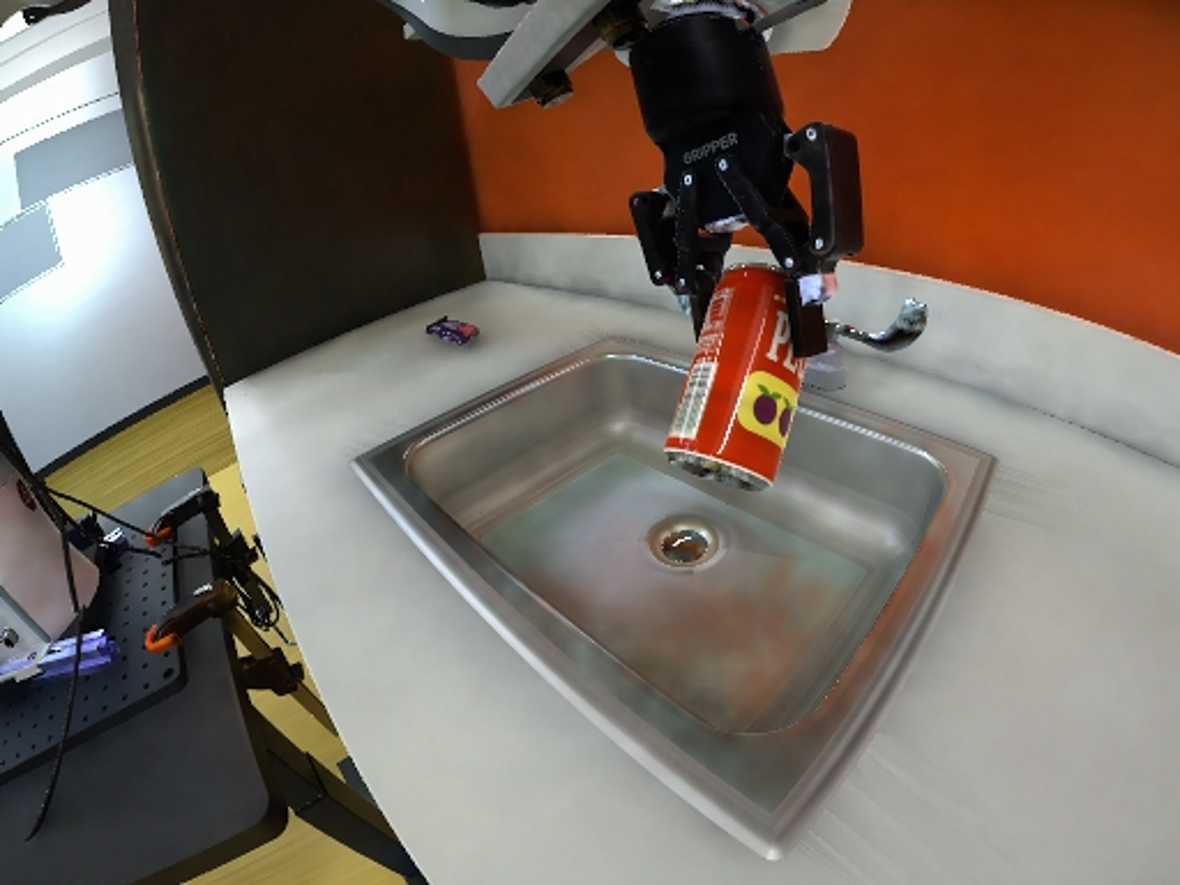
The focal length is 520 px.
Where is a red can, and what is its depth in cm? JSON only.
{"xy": [720, 434], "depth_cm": 21.9}
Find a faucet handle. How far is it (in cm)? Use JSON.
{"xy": [886, 339], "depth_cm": 40.4}
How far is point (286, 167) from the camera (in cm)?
71.7
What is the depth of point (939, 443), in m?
0.370
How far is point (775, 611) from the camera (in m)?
0.394
